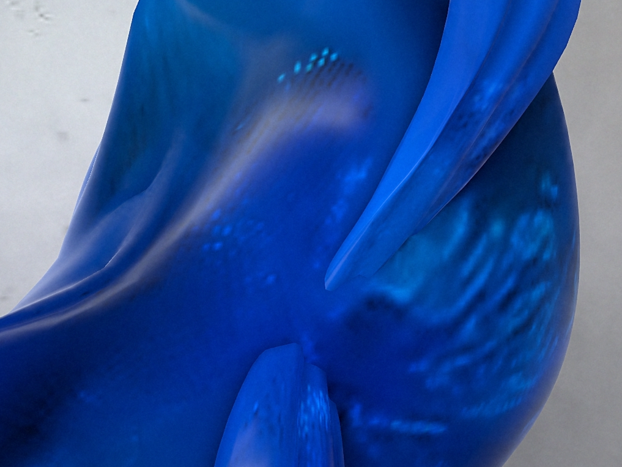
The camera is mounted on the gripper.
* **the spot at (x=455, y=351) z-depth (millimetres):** 95
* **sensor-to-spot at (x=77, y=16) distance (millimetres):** 249
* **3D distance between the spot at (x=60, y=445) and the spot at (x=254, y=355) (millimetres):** 33
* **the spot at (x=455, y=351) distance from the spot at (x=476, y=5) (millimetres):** 61
